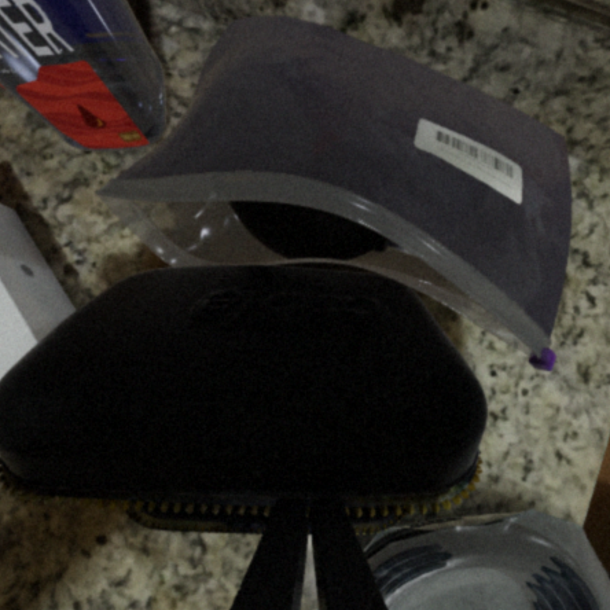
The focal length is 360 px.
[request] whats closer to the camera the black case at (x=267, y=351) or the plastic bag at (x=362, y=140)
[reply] That would be the black case.
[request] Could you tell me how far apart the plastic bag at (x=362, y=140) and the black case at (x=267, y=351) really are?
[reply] I get 8.0 cm.
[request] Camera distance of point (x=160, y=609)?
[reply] Roughly 19.1 cm from the viewpoint.
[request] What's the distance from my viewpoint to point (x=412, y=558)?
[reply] The depth is 16.8 cm.
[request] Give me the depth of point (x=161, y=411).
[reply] Around 8.3 cm.
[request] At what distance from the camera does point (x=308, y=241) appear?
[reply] The camera is 16.0 cm from point (x=308, y=241).
